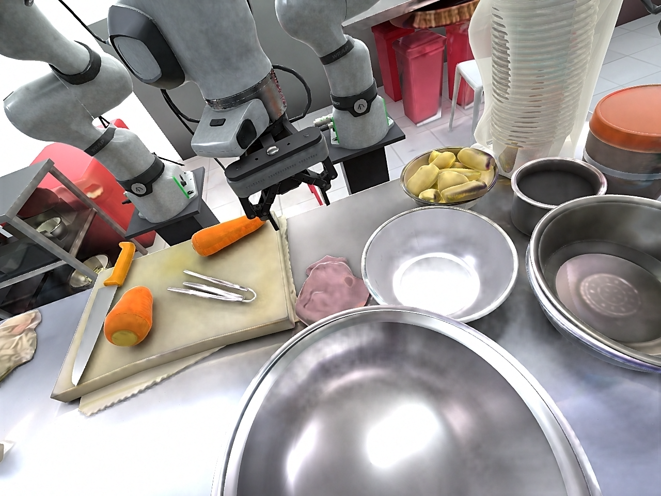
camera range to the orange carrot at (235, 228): 27 inches
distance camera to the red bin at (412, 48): 79 inches
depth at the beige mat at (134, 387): 22 inches
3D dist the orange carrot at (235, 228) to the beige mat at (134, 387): 14 inches
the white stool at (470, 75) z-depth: 70 inches
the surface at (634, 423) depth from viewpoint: 14 inches
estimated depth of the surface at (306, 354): 16 inches
